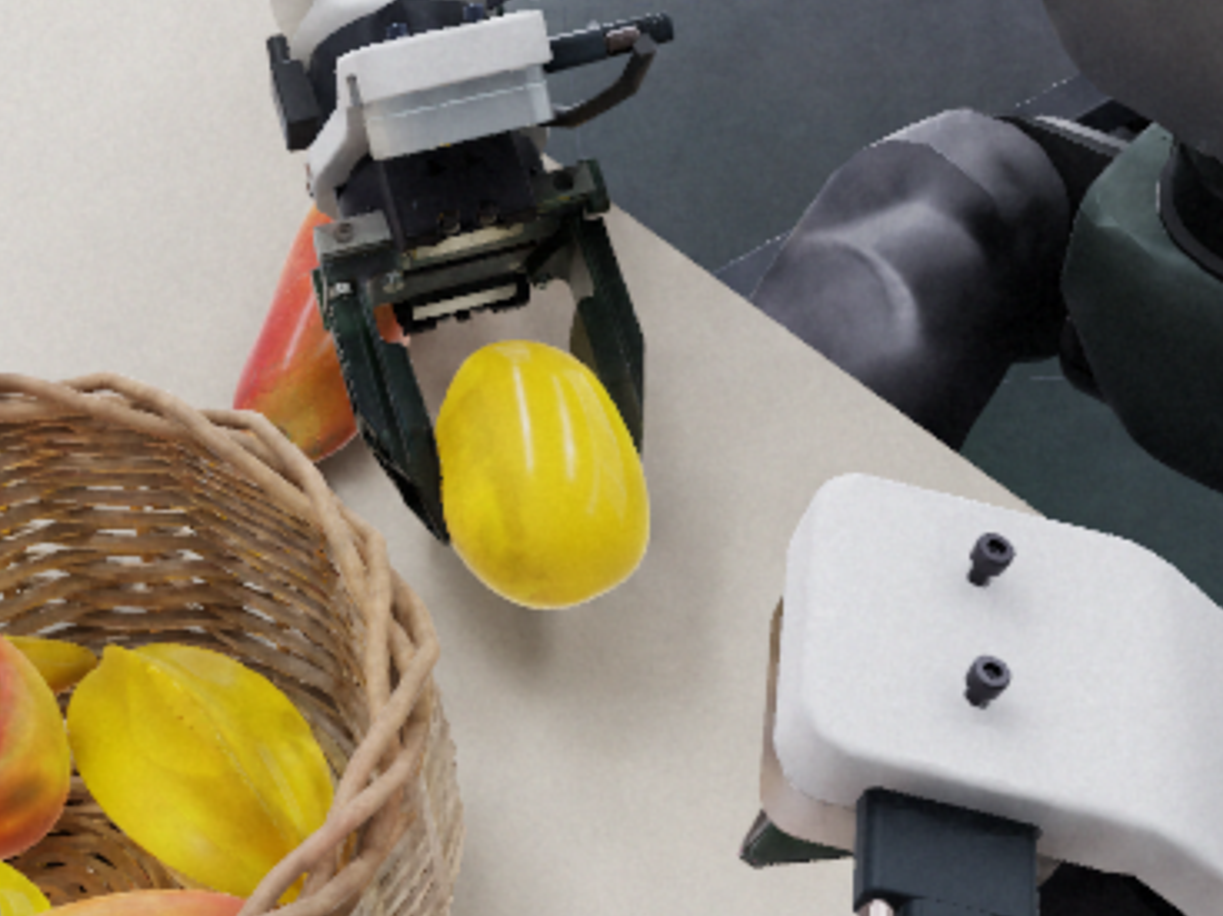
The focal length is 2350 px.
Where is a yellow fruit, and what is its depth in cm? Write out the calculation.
Pixel: (508, 458)
Edges: (493, 343), (579, 602)
Size in pixels = √((579 - 493)² + (602 - 343)²) = 273 px
Real size ≈ 7.1 cm
Depth = focal length · real size / size in pixels = 2350 · 7.1 / 273 = 61.1 cm
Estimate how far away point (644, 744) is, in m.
0.61
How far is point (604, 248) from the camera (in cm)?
62.2
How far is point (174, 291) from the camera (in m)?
0.75
